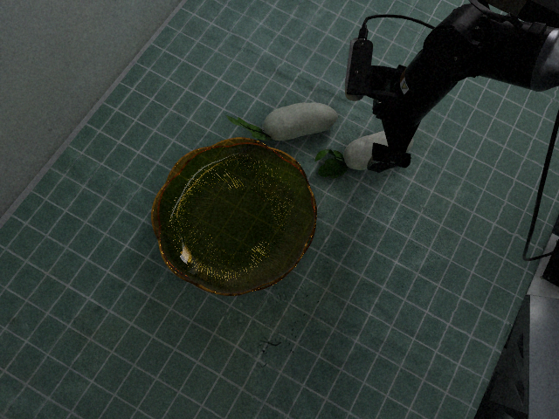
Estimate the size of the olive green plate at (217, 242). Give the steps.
Real span ≈ 24.6 cm
Opposite edges: (158, 242), (311, 191)
Span in the image = √((311 − 158)² + (242 − 191)²) = 161 px
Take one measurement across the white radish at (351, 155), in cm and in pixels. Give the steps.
Real span ≈ 4.4 cm
Opposite edges: (348, 144), (356, 169)
Span in the image = √((356 − 348)² + (169 − 144)²) = 26 px
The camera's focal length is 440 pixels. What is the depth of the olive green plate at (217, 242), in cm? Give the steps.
Depth = focal length × real span ÷ span in the image = 440 × 24.6 ÷ 161 = 67.2 cm
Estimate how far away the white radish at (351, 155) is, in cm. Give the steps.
Depth = focal length × real span ÷ span in the image = 440 × 4.4 ÷ 26 = 74.5 cm
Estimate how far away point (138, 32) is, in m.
0.78
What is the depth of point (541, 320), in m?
0.71
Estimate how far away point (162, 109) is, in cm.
76.7
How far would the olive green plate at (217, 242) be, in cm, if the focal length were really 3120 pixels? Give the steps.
Depth = focal length × real span ÷ span in the image = 3120 × 24.6 ÷ 161 = 476.7 cm
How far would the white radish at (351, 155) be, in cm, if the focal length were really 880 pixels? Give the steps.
Depth = focal length × real span ÷ span in the image = 880 × 4.4 ÷ 26 = 148.9 cm
